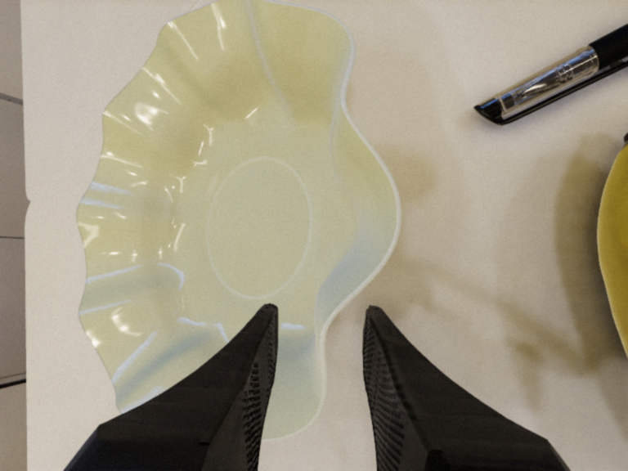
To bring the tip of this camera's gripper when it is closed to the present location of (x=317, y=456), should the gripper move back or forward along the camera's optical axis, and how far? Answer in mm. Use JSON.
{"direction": "forward", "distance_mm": 42}

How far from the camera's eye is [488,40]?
0.435 ft

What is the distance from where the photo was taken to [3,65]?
0.829 m

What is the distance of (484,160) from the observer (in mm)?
129

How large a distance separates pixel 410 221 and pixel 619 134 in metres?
0.077

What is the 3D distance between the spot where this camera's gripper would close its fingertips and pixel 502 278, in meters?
0.075

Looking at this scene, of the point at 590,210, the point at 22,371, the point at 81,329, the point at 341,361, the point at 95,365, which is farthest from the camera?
the point at 22,371

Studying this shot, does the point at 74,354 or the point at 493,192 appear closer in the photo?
the point at 493,192

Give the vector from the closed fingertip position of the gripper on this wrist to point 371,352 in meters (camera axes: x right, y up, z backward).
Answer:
(0.016, -0.003, 0.018)

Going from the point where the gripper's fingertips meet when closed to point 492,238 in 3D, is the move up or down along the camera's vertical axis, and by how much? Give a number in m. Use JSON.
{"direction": "up", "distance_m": 0.033}

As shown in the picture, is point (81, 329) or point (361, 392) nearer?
point (361, 392)

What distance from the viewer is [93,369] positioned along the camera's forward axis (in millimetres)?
301

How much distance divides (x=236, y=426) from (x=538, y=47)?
0.166 metres

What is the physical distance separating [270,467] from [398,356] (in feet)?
0.481

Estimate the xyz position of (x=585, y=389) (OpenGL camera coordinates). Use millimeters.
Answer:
(94, -53, -106)

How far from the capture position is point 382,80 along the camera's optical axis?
0.159 metres

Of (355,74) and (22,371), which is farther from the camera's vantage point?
(22,371)

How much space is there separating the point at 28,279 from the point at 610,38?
60.6 centimetres

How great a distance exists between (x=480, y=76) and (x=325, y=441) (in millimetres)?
189

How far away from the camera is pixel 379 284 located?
15.0cm

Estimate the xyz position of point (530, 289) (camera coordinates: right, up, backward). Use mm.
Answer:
(82, -21, -117)

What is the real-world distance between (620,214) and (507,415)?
0.082 meters

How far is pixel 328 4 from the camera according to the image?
0.597 feet

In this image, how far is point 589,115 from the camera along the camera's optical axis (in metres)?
0.112

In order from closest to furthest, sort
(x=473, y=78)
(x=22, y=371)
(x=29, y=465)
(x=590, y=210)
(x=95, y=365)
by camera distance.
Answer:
(x=590, y=210)
(x=473, y=78)
(x=95, y=365)
(x=29, y=465)
(x=22, y=371)

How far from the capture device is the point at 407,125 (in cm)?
14.9

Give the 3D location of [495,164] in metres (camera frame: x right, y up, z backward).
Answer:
(0.075, 0.029, -0.127)
